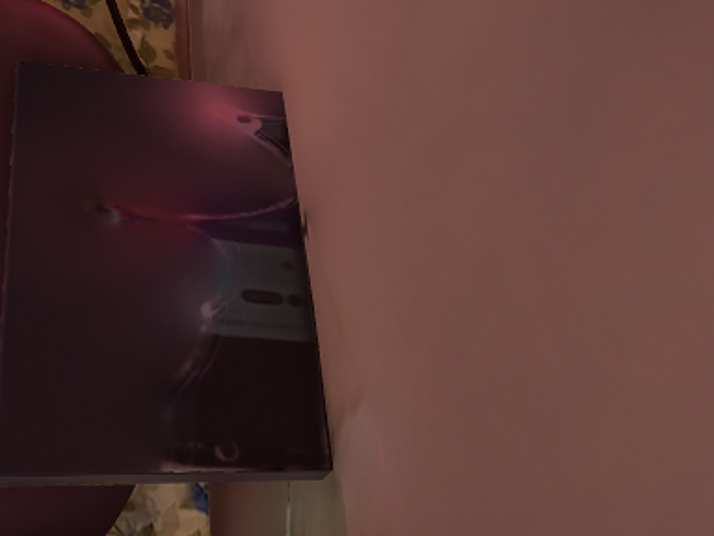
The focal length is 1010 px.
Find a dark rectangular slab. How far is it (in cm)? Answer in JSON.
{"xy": [186, 276], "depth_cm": 37.1}
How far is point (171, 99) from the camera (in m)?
0.412
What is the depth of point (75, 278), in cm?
35.6
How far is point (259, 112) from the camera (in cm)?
42.4
